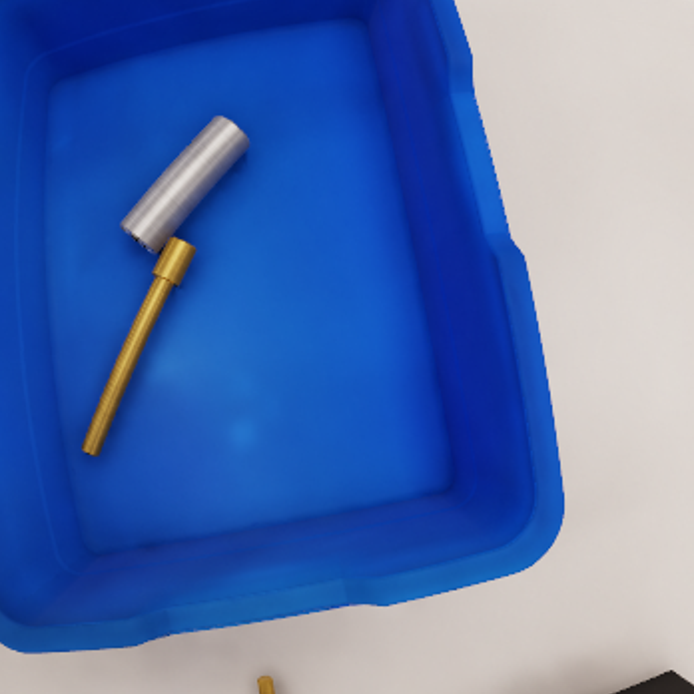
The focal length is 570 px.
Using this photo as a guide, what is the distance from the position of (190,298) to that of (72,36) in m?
0.17

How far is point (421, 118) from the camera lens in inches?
9.66

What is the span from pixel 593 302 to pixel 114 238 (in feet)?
0.82

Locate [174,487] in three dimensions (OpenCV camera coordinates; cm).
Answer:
(-8.4, 6.5, 25.8)

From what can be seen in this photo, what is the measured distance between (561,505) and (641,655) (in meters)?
0.15

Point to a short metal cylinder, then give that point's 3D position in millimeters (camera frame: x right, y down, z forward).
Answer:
(228, 140), at (-58, -101, 261)

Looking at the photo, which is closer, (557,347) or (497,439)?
(497,439)

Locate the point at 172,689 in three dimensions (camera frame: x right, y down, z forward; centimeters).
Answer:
(-9.5, 17.0, 24.4)

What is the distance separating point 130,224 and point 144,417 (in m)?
0.09

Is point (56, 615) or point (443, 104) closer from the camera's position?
point (56, 615)

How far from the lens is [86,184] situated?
0.28 metres

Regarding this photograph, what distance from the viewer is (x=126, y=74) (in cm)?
29.1

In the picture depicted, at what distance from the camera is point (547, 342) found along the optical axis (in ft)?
0.90

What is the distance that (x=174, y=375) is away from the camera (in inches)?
10.47

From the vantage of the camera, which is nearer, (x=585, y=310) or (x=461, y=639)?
(x=461, y=639)

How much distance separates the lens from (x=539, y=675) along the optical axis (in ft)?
0.81

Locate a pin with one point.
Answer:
[114,391]

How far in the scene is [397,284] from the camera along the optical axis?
0.28 meters

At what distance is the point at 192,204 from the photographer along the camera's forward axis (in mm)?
264
